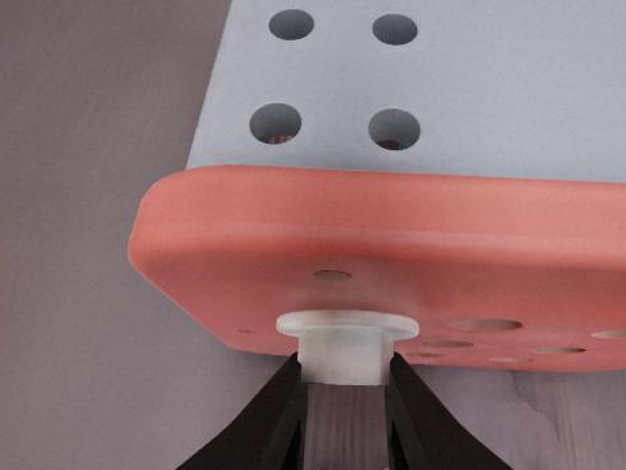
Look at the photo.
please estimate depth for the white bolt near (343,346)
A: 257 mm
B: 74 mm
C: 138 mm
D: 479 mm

B

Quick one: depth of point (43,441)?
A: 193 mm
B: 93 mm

A

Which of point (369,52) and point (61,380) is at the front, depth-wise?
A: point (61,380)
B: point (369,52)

B

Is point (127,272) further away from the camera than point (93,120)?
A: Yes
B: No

B

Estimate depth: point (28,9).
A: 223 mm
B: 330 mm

B

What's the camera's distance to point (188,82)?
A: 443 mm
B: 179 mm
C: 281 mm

C

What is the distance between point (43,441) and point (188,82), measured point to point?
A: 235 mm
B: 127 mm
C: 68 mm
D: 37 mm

A

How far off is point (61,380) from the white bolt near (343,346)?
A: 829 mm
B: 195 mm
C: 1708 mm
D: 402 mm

B

